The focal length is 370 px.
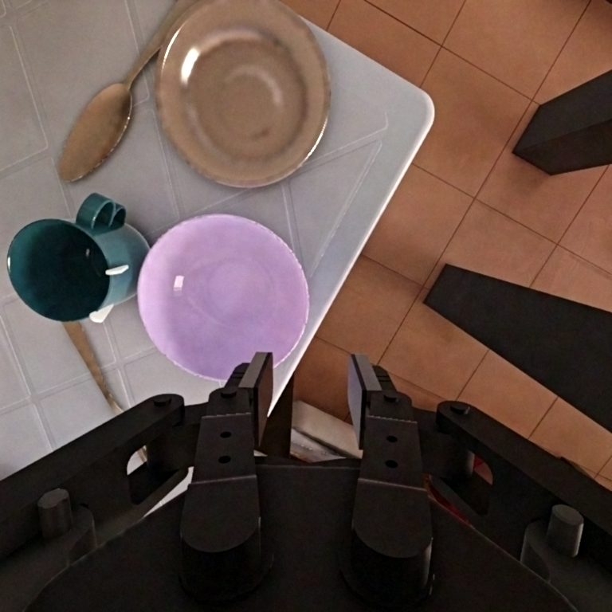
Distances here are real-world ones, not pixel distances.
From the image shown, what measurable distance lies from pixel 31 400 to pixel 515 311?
789 mm

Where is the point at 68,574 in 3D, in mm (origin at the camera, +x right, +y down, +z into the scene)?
(-37, 42, 57)

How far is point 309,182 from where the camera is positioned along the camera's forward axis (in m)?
0.366

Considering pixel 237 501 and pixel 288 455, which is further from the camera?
pixel 288 455

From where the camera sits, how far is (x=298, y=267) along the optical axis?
319 mm

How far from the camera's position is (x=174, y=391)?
0.422 metres

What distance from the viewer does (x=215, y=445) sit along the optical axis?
80mm

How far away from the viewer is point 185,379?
0.418 meters

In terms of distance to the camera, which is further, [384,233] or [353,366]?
[384,233]

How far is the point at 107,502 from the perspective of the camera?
8.6cm

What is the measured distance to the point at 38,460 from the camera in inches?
3.22

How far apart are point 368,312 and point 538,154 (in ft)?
2.086

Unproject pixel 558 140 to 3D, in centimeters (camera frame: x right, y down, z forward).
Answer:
(60.7, -39.8, 89.1)

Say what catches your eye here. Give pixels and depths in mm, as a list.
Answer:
- metal fork [82,343]: 403 mm
- metal spoon [97,130]: 355 mm
- dark teal mug [61,272]: 349 mm
- purple bowl [186,289]: 378 mm
- small metal dish [233,84]: 342 mm

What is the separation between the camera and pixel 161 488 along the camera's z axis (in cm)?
10.3

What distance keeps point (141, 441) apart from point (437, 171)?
3.825 ft

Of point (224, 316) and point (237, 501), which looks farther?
point (224, 316)

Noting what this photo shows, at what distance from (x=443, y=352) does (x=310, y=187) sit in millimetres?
994
